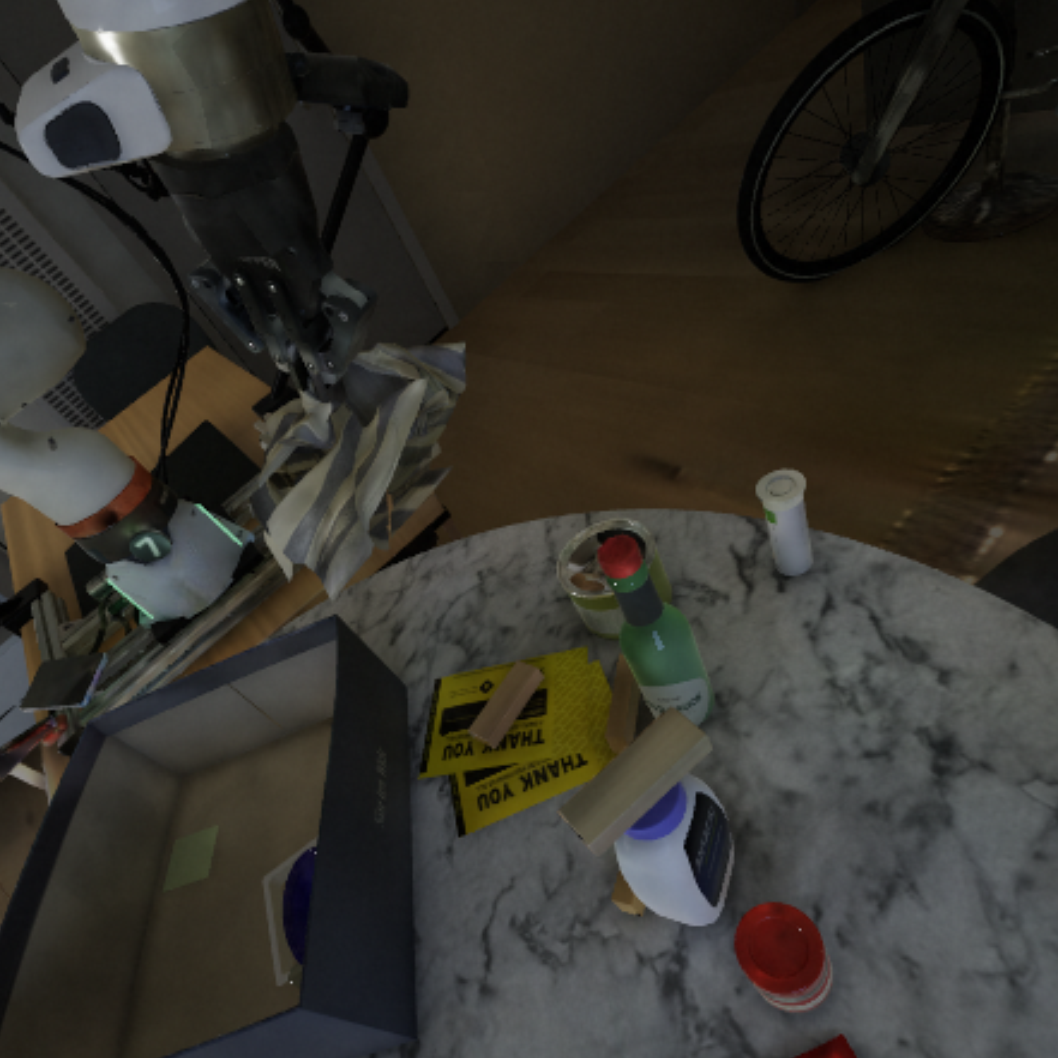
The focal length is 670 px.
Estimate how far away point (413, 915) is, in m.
0.502
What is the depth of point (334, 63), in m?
0.362
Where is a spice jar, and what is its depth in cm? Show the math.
Location: (788, 984)
Opposite edges: (753, 909), (818, 1007)
Size in pixels = sqrt((818 - 753)^2 + (1007 - 909)^2) = 118 px
Physical size ≈ 6.4 cm
Distance from the camera = focal length * physical size / size in pixels = 670 * 6.4 / 118 = 36.3 cm
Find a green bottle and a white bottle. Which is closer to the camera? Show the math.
Green bottle: pixel (648, 624), depth ≈ 42.6 cm
White bottle: pixel (677, 891), depth ≈ 35.4 cm
Compare the depths: 35.4 < 42.6
Closer: white bottle
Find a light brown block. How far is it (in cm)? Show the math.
Location: (586, 809)
Opposite edges: (578, 834), (693, 724)
Size in pixels = sqrt((693 - 578)^2 + (834 - 724)^2) = 159 px
Physical size ≈ 7.5 cm
Distance from the camera = focal length * physical size / size in pixels = 670 * 7.5 / 159 = 31.6 cm
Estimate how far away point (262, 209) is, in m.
0.357
